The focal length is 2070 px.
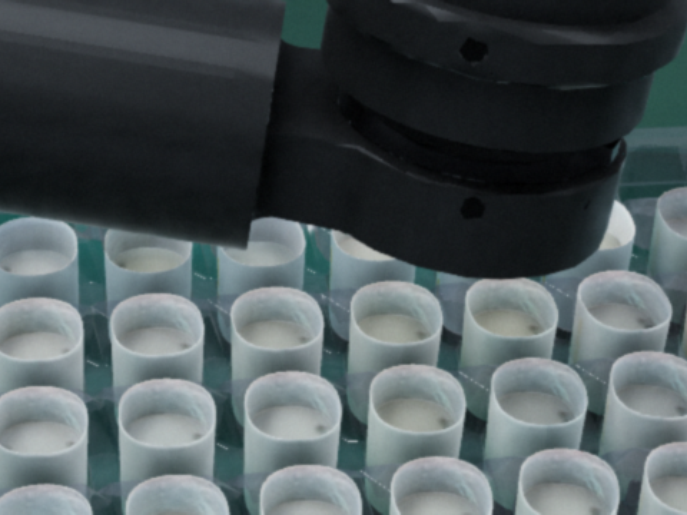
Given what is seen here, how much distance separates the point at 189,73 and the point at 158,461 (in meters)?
0.23

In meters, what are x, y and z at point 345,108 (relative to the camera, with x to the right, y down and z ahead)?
(0.000, -0.027, 0.372)

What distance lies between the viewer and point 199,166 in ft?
1.18

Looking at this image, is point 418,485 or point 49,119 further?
point 418,485

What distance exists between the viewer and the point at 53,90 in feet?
1.17

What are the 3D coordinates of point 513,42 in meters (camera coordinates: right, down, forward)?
(0.027, -0.035, 0.335)

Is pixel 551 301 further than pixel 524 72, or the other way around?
pixel 551 301

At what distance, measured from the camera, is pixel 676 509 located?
1.833 ft

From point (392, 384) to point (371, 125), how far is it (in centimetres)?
24.4

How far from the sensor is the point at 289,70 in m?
0.38

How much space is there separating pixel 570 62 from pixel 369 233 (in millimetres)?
51

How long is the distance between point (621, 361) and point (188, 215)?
269 millimetres

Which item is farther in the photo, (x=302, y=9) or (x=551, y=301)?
(x=302, y=9)

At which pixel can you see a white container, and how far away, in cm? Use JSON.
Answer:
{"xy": [35, 427], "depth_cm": 59.2}

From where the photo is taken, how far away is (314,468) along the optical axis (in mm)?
567

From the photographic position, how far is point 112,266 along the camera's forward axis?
0.63 metres

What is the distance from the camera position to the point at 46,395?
58.9cm

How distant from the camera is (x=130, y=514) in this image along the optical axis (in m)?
0.56
